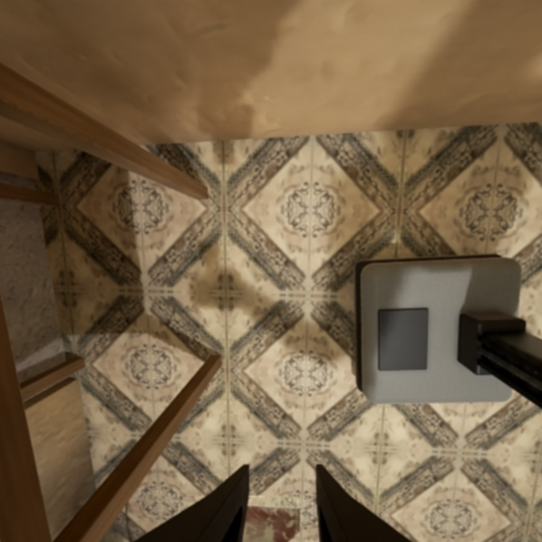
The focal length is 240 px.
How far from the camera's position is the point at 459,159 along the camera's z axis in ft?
2.595

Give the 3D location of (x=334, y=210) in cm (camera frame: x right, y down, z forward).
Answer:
(24.7, -22.0, 87.2)

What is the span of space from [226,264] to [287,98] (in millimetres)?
574

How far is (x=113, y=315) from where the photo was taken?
3.435 feet

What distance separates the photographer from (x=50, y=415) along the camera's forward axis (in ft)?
3.242

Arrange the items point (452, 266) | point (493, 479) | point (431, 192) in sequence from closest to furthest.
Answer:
point (452, 266) < point (431, 192) < point (493, 479)

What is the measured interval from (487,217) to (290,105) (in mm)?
786

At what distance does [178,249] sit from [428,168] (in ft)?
3.211

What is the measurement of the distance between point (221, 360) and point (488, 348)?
89.7cm

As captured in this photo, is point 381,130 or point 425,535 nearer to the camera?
point 381,130

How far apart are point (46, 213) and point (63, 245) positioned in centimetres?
13.4

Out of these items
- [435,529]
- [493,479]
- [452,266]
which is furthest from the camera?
[435,529]

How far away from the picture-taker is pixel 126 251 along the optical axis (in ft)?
3.309

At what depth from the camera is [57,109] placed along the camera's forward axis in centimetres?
39.0

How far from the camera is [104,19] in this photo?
17.64 inches

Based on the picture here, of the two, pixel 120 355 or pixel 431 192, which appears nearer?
pixel 431 192

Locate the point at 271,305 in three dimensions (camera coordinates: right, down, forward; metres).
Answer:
(0.012, 0.143, 0.945)

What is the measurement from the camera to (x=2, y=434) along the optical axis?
310 mm

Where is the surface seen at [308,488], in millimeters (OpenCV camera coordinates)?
(175, 966, 1004)

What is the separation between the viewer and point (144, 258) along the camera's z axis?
39.41 inches

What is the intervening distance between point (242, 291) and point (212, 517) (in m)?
0.896

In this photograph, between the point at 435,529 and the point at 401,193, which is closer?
the point at 401,193

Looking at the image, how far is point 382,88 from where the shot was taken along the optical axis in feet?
1.960
